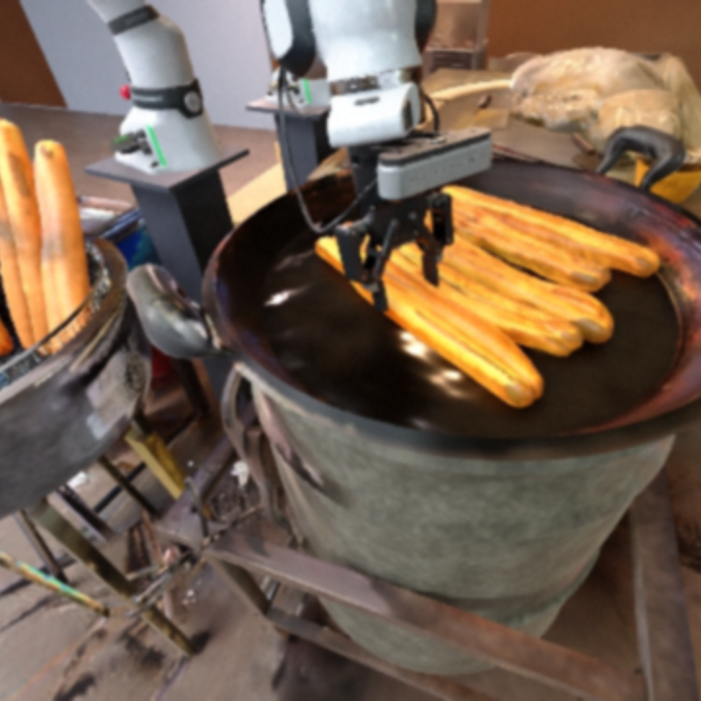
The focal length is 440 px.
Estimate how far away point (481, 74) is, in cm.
171.4
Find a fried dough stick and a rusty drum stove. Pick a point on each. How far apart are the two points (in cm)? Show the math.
Fried dough stick: pixel (520, 384), depth ≈ 41.2 cm
Rusty drum stove: pixel (491, 561), depth ≈ 47.2 cm
Difference in the image plane ≈ 19.4 cm
Depth difference = 47.2 - 41.2 = 6.0 cm
Straight-line distance = sqrt(difference in the image plane^2 + depth difference^2) = sqrt(19.4^2 + 6.0^2) = 20.3 cm
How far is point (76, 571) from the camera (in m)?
1.142
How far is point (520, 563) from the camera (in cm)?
48.3
